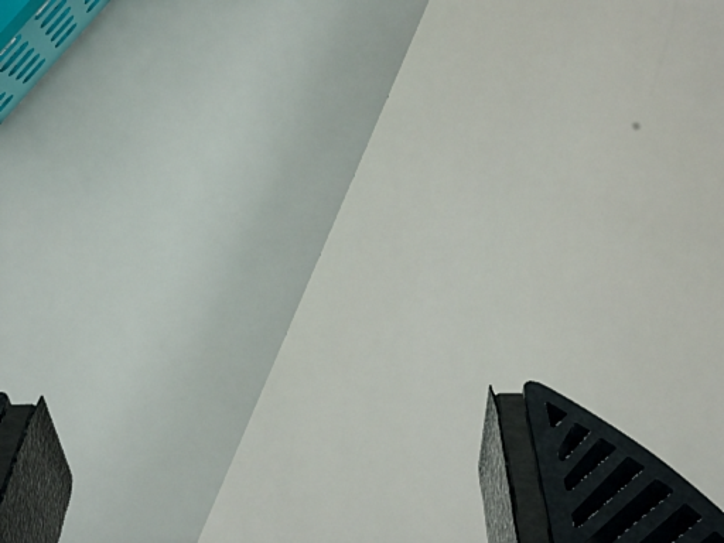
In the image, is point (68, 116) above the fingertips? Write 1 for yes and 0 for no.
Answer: 1.
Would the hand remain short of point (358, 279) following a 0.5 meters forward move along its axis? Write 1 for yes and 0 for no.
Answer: 0
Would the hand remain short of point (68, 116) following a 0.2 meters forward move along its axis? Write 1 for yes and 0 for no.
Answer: 1
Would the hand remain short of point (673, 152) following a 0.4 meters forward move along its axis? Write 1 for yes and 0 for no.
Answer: 0
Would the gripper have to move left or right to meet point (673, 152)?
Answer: Right.
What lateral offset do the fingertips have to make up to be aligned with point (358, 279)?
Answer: Right 1.1 centimeters.
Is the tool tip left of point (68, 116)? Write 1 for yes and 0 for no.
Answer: 0
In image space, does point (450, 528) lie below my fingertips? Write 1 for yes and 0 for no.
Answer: 1.
